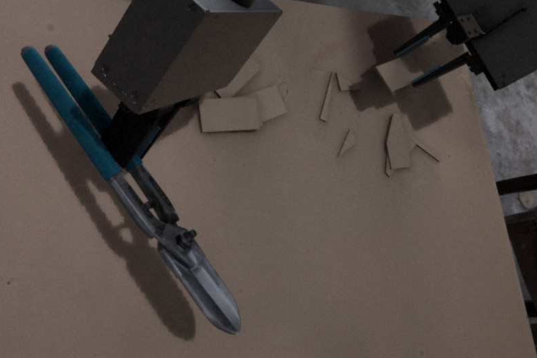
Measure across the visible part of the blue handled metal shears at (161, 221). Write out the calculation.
Physical size ≈ 27.7 cm
Edge pixels: (28, 45), (240, 327)
Apparent size = √((240 - 28)² + (327 - 45)²) = 353 px
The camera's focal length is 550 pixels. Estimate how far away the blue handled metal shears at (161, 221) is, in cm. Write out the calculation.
Distance = focal length · physical size / apparent size = 550 · 27.7 / 353 = 43.2 cm
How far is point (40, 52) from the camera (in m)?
0.522
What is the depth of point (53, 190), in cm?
49.8
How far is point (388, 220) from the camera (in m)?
0.703
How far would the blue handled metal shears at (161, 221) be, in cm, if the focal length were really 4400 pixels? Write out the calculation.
Distance = focal length · physical size / apparent size = 4400 · 27.7 / 353 = 345.3 cm
